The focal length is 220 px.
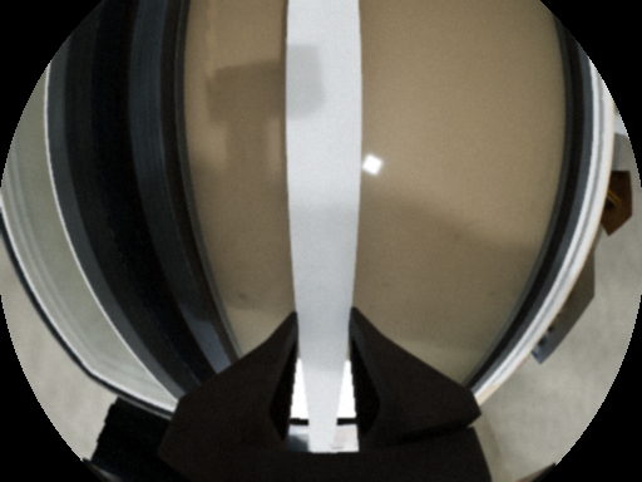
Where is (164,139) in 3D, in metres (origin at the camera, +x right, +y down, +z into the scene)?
(-0.076, -0.049, 0.083)

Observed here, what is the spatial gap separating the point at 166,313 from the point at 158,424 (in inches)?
12.45

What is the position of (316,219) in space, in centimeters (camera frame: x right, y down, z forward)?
(-0.2, -0.9, 8.7)

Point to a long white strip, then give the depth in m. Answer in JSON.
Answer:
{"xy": [319, 35], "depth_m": 0.058}

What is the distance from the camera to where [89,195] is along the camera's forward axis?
0.215 ft

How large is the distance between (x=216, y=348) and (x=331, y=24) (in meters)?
0.204

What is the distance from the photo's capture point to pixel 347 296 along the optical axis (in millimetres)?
102

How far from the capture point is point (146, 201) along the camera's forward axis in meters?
0.094

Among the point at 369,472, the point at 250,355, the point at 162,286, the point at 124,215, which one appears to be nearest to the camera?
the point at 369,472

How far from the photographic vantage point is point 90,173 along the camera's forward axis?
0.211 ft

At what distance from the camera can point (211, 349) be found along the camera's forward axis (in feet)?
0.481

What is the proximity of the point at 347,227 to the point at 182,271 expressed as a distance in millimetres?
98

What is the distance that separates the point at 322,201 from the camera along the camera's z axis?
8.4 centimetres

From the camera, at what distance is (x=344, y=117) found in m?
0.071

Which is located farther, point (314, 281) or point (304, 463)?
point (314, 281)

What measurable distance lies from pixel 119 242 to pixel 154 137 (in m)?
0.060

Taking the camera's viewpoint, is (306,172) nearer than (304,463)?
No

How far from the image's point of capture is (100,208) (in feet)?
0.243
